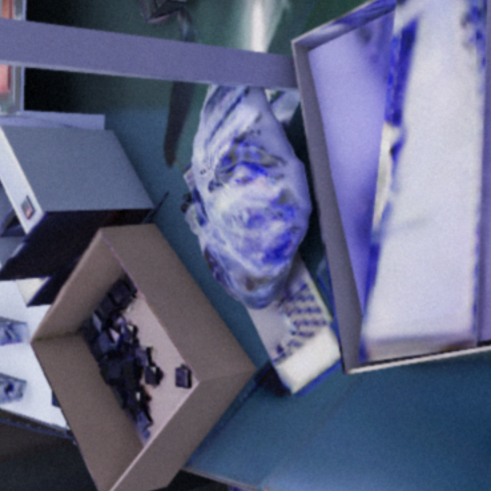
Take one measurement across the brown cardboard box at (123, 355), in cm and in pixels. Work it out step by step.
Real span ~ 23.2 cm
Edges: (68, 276), (192, 453)
Span in the image = sqrt((192 - 68)**2 + (453 - 276)**2) = 216 px
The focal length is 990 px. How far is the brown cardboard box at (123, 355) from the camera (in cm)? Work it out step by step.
Depth = focal length * real span / span in the image = 990 * 23.2 / 216 = 106.3 cm
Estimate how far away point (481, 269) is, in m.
0.756
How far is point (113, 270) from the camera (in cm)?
110.8
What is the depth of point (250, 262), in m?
0.842
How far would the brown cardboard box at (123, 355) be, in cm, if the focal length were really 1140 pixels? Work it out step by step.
Depth = focal length * real span / span in the image = 1140 * 23.2 / 216 = 122.4 cm
